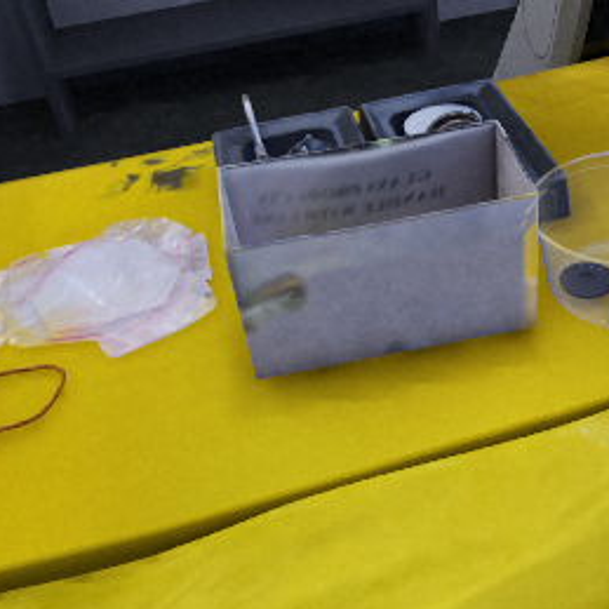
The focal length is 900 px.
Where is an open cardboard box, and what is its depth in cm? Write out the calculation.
Position in the image: (328, 295)
Edge pixels: (230, 275), (537, 216)
Size in pixels = sqrt((537 - 230)^2 + (275 - 216)^2) = 313 px
True size: about 18.6 cm
Depth = focal length * true size / size in pixels = 900 * 18.6 / 313 = 53.5 cm
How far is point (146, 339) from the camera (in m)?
0.624
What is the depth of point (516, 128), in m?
0.744
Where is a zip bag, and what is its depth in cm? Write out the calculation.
Position in the image: (175, 318)
Edge pixels: (101, 349), (211, 288)
Size in pixels = sqrt((211 - 101)^2 + (349 - 288)^2) = 126 px
True size: about 9.0 cm
Depth = focal length * true size / size in pixels = 900 * 9.0 / 126 = 64.3 cm
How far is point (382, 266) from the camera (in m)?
0.542
